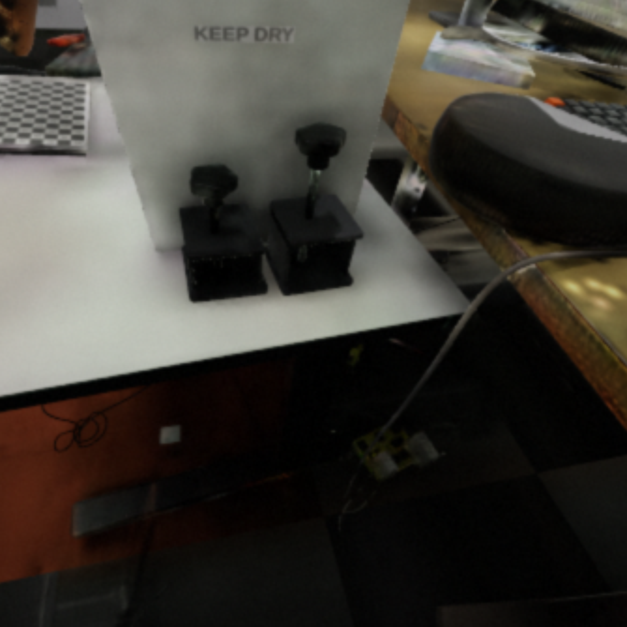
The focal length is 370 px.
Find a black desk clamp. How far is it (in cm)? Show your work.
Pixel: (206, 249)
Edge pixels: (212, 164), (228, 299)
Size in pixels = sqrt((228 - 212)**2 + (299 - 164)**2) = 136 px
Physical size ~ 13.1 cm
Distance from the camera = focal length * physical size / size in pixels = 370 * 13.1 / 136 = 35.6 cm
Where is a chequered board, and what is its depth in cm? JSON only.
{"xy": [40, 118], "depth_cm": 63.4}
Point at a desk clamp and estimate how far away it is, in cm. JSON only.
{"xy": [313, 255], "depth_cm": 45.5}
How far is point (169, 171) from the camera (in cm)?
37.2
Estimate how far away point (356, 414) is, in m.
1.048
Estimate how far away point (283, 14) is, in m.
0.289
